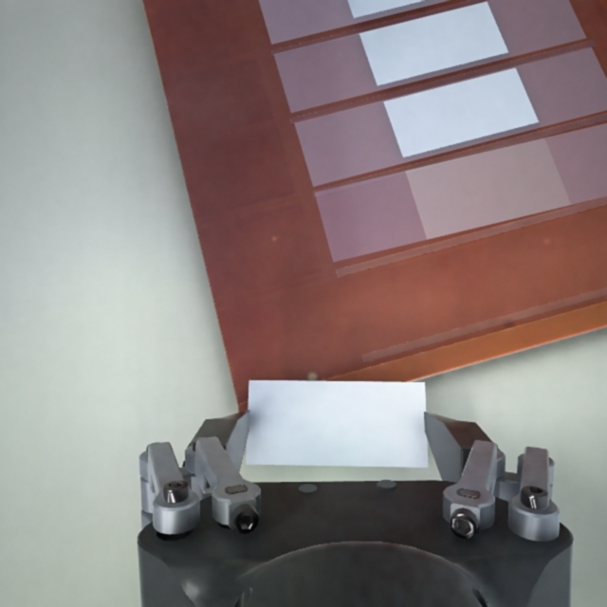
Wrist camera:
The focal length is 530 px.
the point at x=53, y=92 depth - 12.6 inches
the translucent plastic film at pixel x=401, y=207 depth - 11.0 inches
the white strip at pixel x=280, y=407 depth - 9.0 inches
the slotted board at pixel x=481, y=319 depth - 10.4 inches
